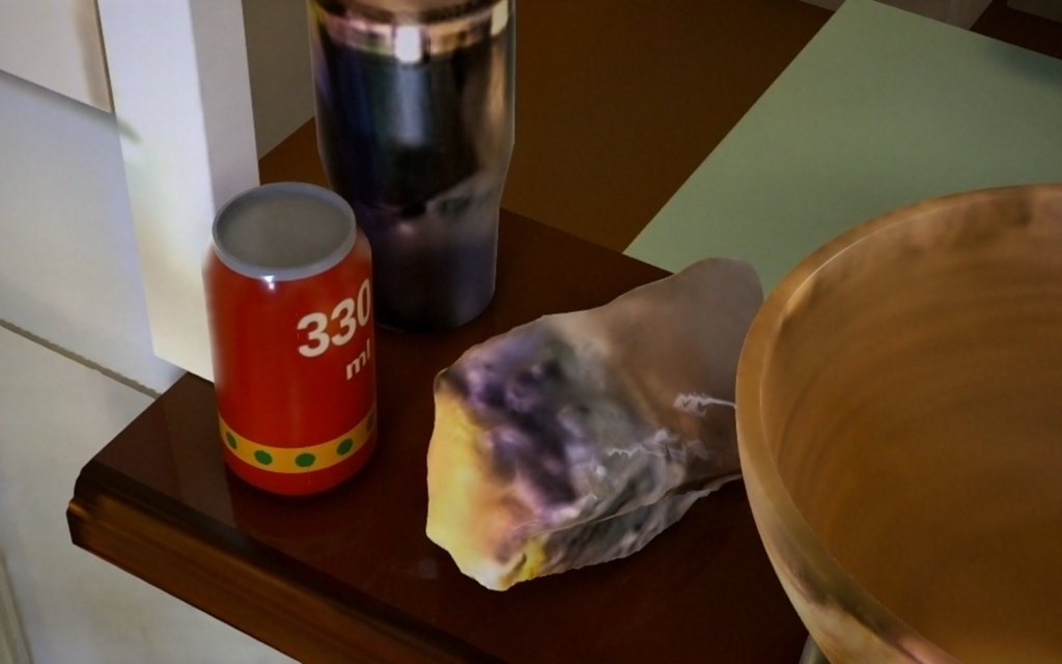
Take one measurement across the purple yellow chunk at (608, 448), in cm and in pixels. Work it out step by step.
Physical span ≈ 9.9 cm
Edge pixels: (560, 314), (643, 546)
Span in the image = √((643 − 560)² + (546 − 314)²) = 246 px
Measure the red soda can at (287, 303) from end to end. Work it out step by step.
Physical span ≈ 12.8 cm
Edge pixels: (281, 182), (299, 495)
Span in the image = √((299 − 281)² + (495 − 182)²) = 314 px
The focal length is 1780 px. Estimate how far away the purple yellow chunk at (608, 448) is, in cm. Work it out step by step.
Distance from the camera = focal length × physical span / span in the image = 1780 × 9.9 / 246 = 71.6 cm
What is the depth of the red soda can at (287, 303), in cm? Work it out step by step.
Distance from the camera = focal length × physical span / span in the image = 1780 × 12.8 / 314 = 72.6 cm
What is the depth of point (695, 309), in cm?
74.0
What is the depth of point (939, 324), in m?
0.706
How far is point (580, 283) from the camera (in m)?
0.852
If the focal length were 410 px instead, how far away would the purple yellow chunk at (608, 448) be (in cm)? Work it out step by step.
Distance from the camera = focal length × physical span / span in the image = 410 × 9.9 / 246 = 16.5 cm
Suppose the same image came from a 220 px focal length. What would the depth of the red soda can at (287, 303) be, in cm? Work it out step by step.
Distance from the camera = focal length × physical span / span in the image = 220 × 12.8 / 314 = 9.0 cm
